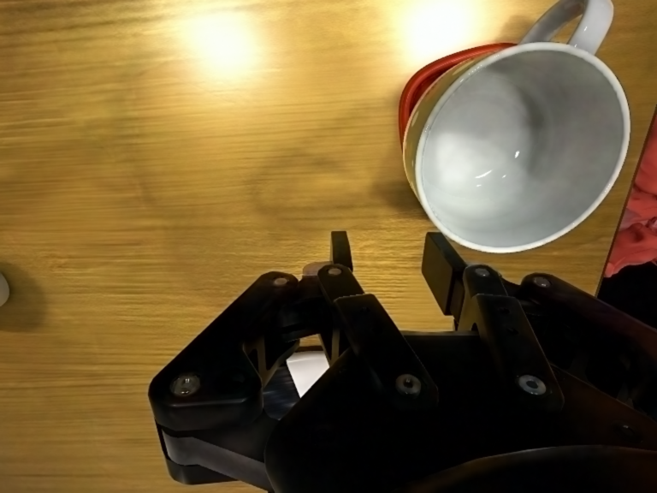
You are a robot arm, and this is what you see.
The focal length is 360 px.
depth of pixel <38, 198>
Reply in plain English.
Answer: In camera coordinates, pixel <38, 198> has a depth of 33 cm.
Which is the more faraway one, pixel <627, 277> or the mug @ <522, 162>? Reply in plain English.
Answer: Looking at pixel <627, 277> and the mug @ <522, 162>, the one further back is pixel <627, 277>.
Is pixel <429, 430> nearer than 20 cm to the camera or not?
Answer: yes
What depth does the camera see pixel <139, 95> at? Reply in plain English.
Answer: Pixel <139, 95> is at a depth of 29 cm.
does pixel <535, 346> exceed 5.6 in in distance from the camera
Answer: no
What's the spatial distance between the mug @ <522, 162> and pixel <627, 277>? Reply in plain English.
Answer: The Euclidean distance from the mug @ <522, 162> to pixel <627, 277> measures 46 cm.
